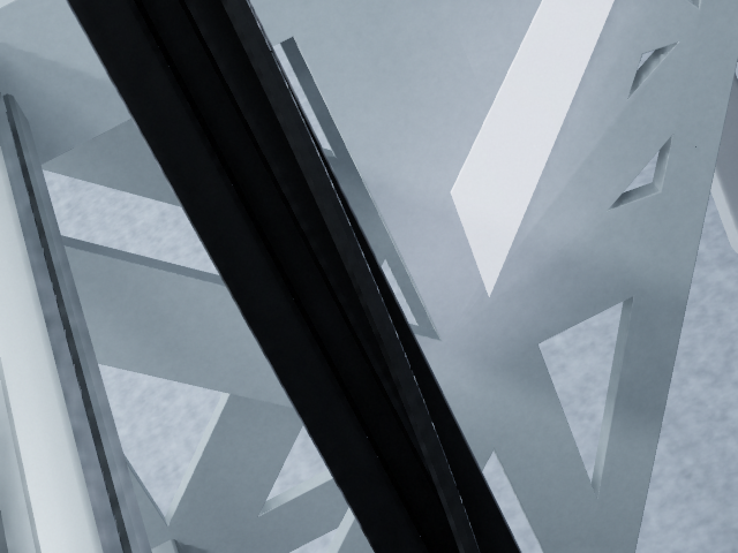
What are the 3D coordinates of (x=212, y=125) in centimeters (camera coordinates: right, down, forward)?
(-3.1, -3.0, 37.5)

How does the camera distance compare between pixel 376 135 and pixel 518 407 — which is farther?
pixel 518 407

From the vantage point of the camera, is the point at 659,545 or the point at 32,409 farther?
the point at 659,545

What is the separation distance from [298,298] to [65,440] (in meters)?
0.061

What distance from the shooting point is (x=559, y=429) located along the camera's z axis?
2.460 feet

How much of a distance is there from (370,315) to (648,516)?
1.002 m

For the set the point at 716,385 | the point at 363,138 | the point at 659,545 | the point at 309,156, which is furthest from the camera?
the point at 716,385

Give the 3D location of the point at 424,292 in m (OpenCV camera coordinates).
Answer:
(0.020, 0.006, 0.699)

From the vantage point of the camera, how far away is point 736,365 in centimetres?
144.1

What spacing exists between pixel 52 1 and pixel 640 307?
0.850 feet

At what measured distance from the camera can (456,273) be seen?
699 mm

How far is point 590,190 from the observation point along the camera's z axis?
697 millimetres

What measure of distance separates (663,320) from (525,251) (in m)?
0.071

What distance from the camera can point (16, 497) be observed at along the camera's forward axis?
0.426 metres

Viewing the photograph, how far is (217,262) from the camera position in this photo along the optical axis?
381mm

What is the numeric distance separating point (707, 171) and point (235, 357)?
7.36 inches

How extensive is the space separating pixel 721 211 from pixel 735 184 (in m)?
0.048

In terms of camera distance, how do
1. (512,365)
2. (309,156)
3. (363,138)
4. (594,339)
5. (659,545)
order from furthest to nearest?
(594,339), (659,545), (512,365), (363,138), (309,156)

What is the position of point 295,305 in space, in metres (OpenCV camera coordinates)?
(-0.015, 0.006, 0.392)

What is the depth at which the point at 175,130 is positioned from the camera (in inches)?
14.30

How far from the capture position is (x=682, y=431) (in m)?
1.411

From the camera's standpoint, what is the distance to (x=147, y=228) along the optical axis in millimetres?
1924

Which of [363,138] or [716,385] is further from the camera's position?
[716,385]
